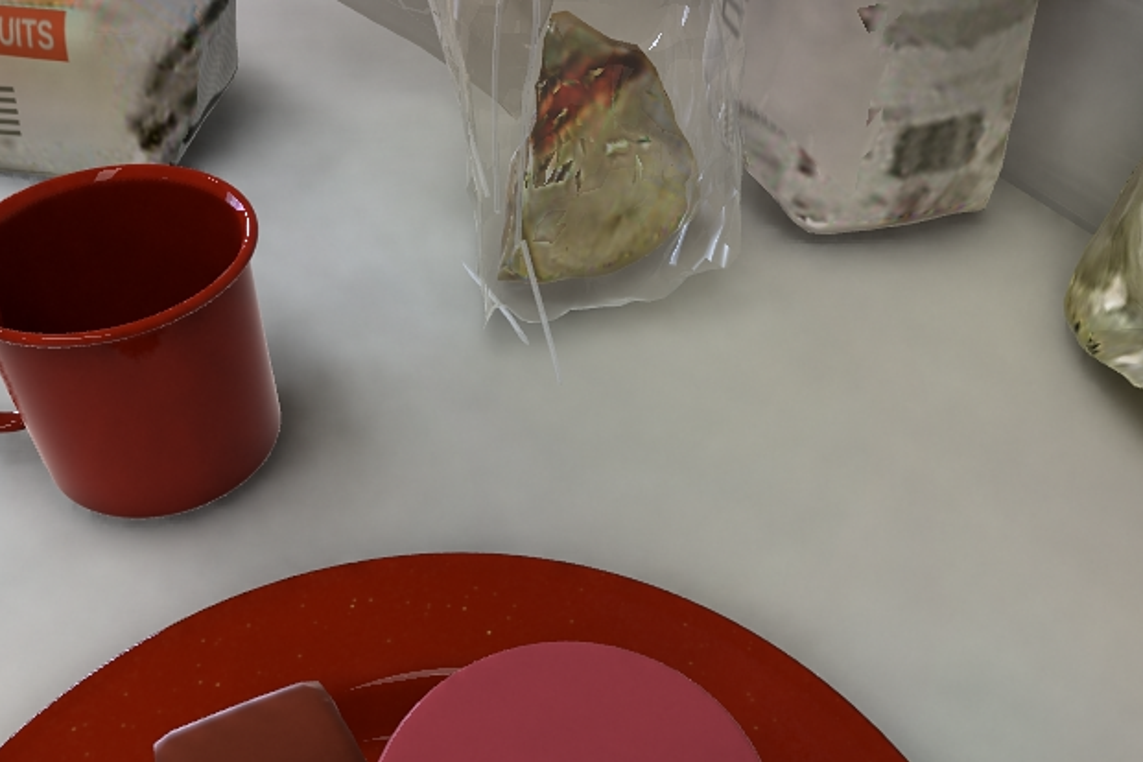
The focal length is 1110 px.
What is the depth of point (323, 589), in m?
0.307
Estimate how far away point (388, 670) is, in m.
0.292
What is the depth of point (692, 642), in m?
0.292
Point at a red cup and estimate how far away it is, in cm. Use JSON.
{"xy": [129, 290], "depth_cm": 38.4}
